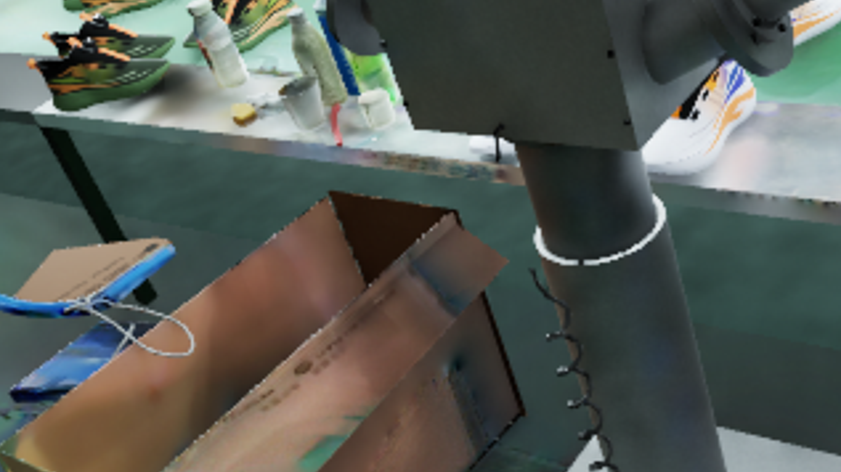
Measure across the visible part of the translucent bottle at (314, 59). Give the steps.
Physical size ≈ 15.1 cm
Endpoints: (299, 29), (338, 105)
Size in pixels = sqrt((338 - 299)^2 + (105 - 29)^2) = 85 px
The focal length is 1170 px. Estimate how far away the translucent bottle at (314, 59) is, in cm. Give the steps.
Distance from the camera = focal length * physical size / size in pixels = 1170 * 15.1 / 85 = 207.8 cm
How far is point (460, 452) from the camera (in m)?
2.289
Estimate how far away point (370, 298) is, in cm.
201.1
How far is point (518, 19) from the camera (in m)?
1.112
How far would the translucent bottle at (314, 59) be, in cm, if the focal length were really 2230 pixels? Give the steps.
Distance from the camera = focal length * physical size / size in pixels = 2230 * 15.1 / 85 = 396.2 cm
